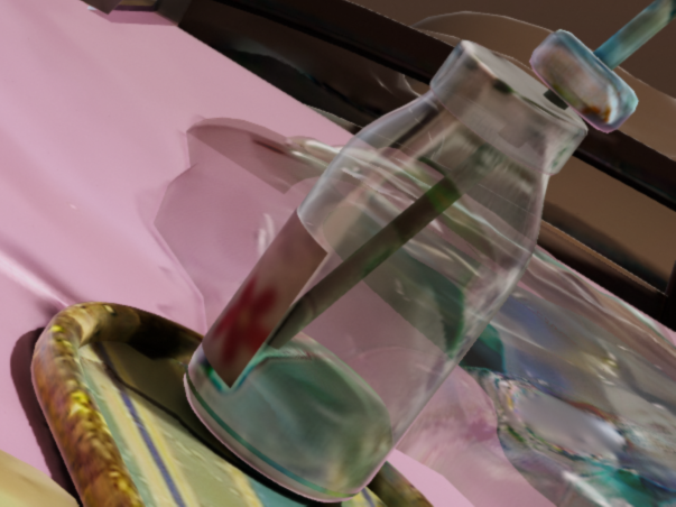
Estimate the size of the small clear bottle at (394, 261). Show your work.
Real span ~ 10.0 cm
Edges: (245, 462), (533, 77)
Apparent span = sqrt((533 - 245)**2 + (462 - 77)**2) = 481 px
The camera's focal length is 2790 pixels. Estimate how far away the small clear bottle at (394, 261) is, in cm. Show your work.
Distance = focal length * real span / apparent span = 2790 * 10.0 / 481 = 58.0 cm
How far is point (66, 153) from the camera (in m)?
0.735
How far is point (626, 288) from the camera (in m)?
1.197
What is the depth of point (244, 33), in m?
1.217
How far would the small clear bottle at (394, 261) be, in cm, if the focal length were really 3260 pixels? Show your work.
Distance = focal length * real span / apparent span = 3260 * 10.0 / 481 = 67.8 cm
